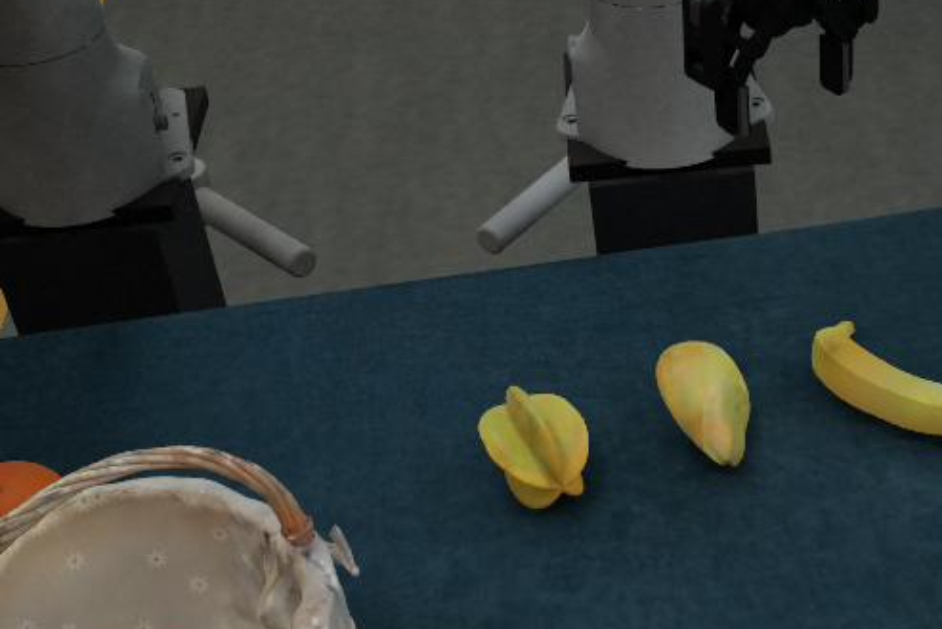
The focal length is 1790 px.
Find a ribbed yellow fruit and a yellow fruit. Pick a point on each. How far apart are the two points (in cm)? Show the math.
Ribbed yellow fruit: pixel (535, 434), depth ≈ 115.3 cm
Yellow fruit: pixel (713, 383), depth ≈ 118.8 cm
Difference in the image plane ≈ 11.9 cm
Depth difference = 118.8 - 115.3 = 3.5 cm
Straight-line distance = √(difference in the image plane² + depth difference²) = √(11.9² + 3.5²) = 12.4 cm
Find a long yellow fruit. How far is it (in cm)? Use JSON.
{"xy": [847, 381], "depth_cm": 122.4}
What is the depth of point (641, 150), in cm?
148.8
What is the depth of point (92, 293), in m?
1.514
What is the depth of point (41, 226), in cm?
147.3
